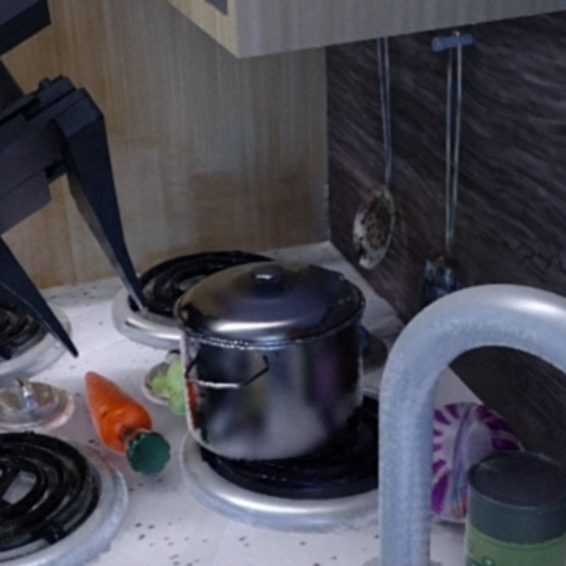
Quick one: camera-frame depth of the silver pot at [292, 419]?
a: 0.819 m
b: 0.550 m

b: 0.550 m

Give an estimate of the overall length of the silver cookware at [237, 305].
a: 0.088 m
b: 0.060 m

a: 0.088 m

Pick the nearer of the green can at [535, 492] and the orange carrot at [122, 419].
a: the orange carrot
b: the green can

b: the green can

